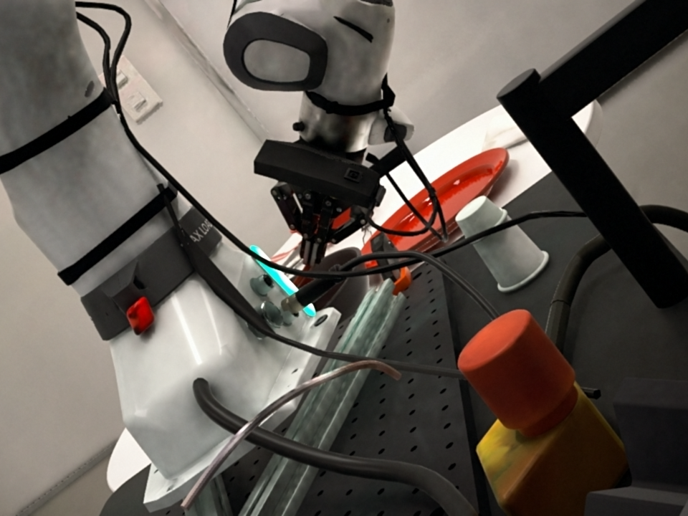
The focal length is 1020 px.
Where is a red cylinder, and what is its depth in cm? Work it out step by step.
Pixel: (533, 388)
Edge pixels: (479, 457), (581, 389)
Apparent size = √((581 - 479)² + (457 - 389)²) = 123 px
Actual size ≈ 5.9 cm
Depth = focal length · actual size / apparent size = 1020 · 5.9 / 123 = 48.9 cm
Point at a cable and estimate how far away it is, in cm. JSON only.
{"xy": [676, 221], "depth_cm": 67.3}
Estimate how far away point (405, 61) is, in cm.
212.0
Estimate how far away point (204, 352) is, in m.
0.708
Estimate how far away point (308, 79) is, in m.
1.073
